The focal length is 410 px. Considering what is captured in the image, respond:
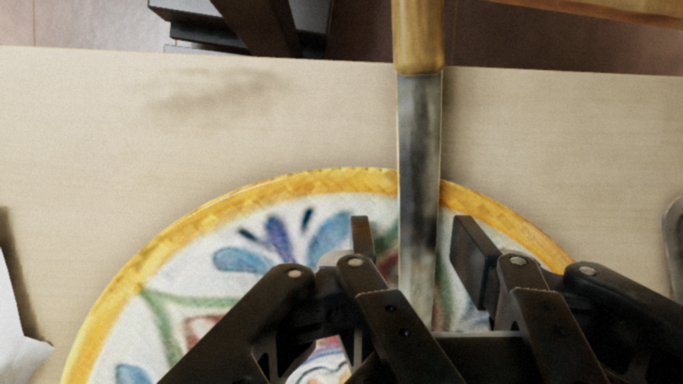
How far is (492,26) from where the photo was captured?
108.0 cm

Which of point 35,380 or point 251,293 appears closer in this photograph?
point 251,293

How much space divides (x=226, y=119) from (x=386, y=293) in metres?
0.121

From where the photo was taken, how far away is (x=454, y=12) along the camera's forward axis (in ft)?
3.523

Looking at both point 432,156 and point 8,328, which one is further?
point 8,328

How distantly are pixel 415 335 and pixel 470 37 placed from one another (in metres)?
1.133

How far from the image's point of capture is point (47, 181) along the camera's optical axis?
188 millimetres

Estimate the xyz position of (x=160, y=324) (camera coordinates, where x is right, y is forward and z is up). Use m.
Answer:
(-0.079, 0.179, -0.058)

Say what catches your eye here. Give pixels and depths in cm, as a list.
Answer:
- utensil [423,137]: 16.2 cm

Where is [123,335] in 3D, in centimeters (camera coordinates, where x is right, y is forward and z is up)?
(-9.5, 17.8, -6.2)

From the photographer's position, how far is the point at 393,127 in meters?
0.188

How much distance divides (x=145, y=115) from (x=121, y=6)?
1.086 metres

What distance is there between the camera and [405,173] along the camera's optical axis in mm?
164

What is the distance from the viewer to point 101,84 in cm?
18.4

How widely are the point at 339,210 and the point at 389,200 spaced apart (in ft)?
0.071

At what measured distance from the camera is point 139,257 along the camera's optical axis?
0.174 metres

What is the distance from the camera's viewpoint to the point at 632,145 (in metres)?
0.192

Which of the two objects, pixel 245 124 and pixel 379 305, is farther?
pixel 245 124
